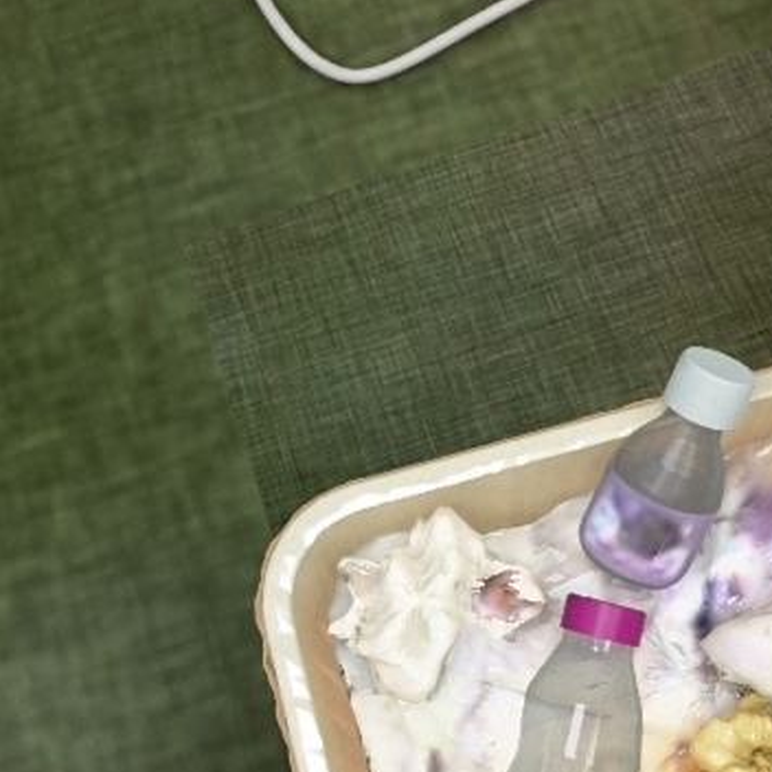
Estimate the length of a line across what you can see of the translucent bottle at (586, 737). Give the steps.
Physical span ≈ 5.1 cm
Edge pixels: (519, 722), (640, 750)
Span in pixels = √((640 - 519)² + (750 - 722)²) = 124 px
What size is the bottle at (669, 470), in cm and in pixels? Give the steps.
Physical span ≈ 10.6 cm
Edge pixels: (616, 578), (728, 356)
Span in pixels = √((728 - 616)² + (578 - 356)²) = 249 px
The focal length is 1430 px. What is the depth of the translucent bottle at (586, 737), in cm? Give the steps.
Depth = focal length × physical span / span in pixels = 1430 × 5.1 / 124 = 58.8 cm
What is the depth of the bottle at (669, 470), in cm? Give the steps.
Depth = focal length × physical span / span in pixels = 1430 × 10.6 / 249 = 60.9 cm
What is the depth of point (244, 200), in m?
1.108
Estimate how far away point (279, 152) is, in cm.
112.2
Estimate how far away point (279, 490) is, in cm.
101.4
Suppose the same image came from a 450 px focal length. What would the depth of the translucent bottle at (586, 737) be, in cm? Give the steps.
Depth = focal length × physical span / span in pixels = 450 × 5.1 / 124 = 18.5 cm
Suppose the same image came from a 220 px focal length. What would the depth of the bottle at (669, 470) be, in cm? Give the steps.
Depth = focal length × physical span / span in pixels = 220 × 10.6 / 249 = 9.4 cm
